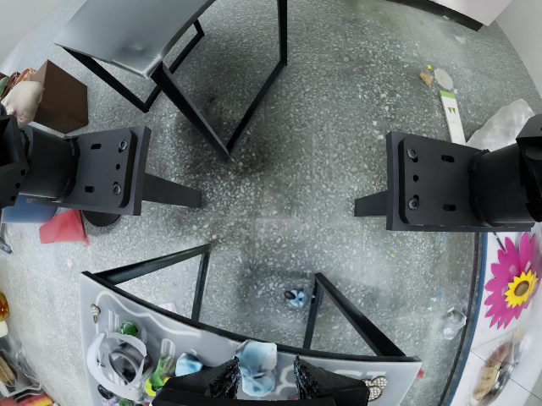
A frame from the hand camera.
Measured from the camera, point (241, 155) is fifty-seven centimetres away.
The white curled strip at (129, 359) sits fourteen centimetres from the camera.
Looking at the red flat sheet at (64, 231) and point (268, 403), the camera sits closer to point (268, 403).
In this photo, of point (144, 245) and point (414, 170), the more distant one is point (144, 245).
